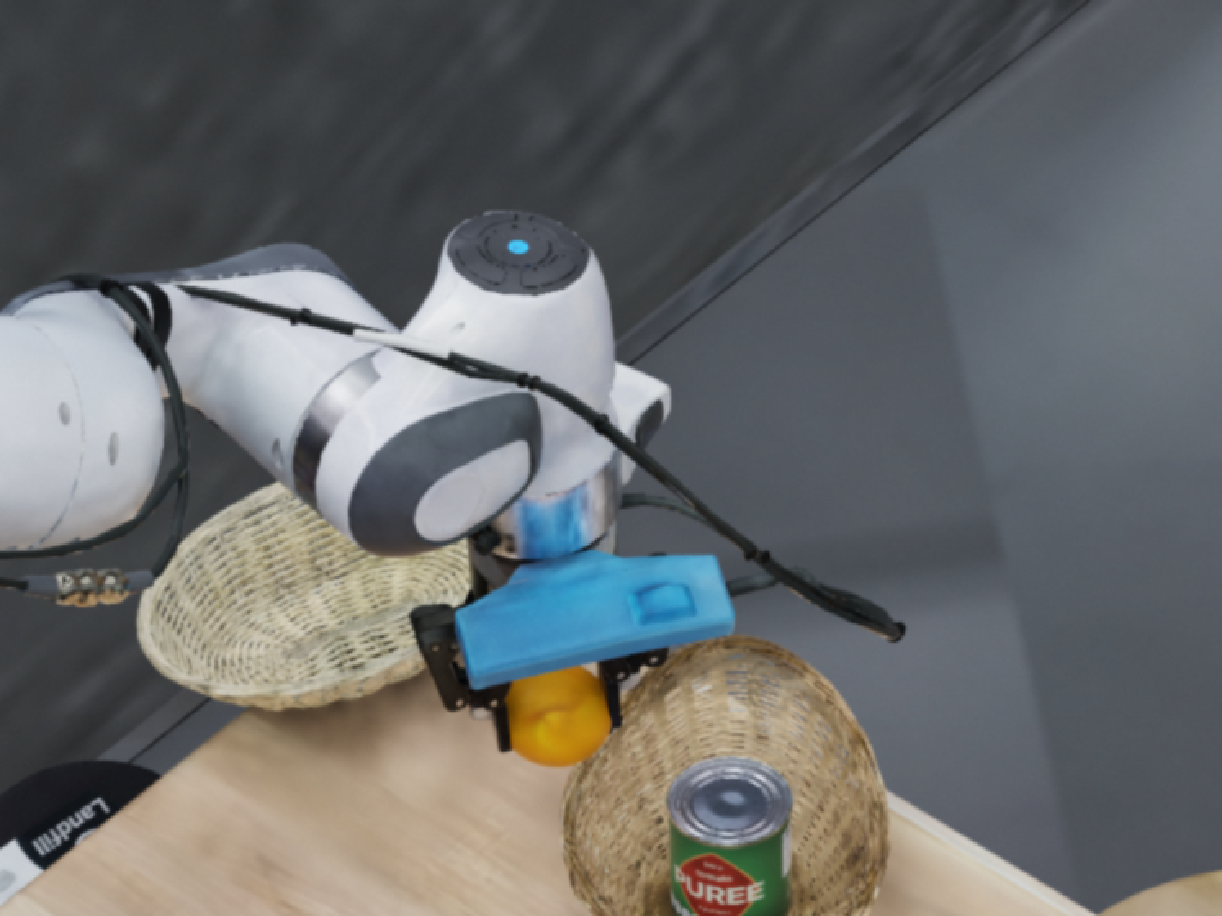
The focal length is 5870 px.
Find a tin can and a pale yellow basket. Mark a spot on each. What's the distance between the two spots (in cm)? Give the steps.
Tin can: pixel (745, 895), depth ≈ 311.5 cm
Pale yellow basket: pixel (259, 650), depth ≈ 332.3 cm
Difference in the image plane ≈ 29.6 cm
Depth difference = 332.3 − 311.5 = 20.8 cm
Distance = √(difference in the image plane² + depth difference²) = √(29.6² + 20.8²) = 36.2 cm
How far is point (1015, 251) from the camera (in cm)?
499.0
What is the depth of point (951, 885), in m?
3.16
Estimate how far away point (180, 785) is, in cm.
326.4
